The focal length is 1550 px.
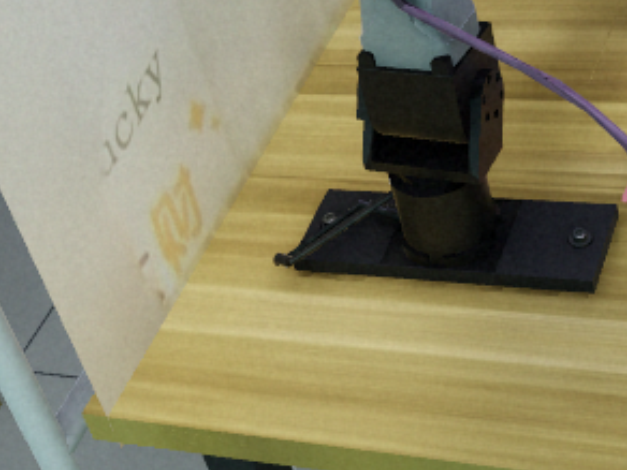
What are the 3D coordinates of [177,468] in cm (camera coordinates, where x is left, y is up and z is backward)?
(17.3, -29.6, -199.1)

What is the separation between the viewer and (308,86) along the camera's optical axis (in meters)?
1.236

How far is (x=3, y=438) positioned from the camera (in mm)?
2111

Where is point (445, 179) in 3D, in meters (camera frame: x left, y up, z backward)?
(-0.083, 0.035, -0.979)

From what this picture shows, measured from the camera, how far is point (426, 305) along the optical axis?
1012mm

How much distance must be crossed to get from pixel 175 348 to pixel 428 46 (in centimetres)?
27.2

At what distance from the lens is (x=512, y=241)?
1018mm

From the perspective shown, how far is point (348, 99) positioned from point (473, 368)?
1.046ft

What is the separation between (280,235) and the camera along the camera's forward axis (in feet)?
3.619

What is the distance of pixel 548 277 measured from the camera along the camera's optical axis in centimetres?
98.4

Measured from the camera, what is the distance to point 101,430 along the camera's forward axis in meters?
1.020

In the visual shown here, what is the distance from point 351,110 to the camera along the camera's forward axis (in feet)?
3.926

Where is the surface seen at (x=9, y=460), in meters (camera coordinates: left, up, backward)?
(0.402, -0.297, -2.077)

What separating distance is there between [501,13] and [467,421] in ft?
1.426

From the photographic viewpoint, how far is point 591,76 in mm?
1155
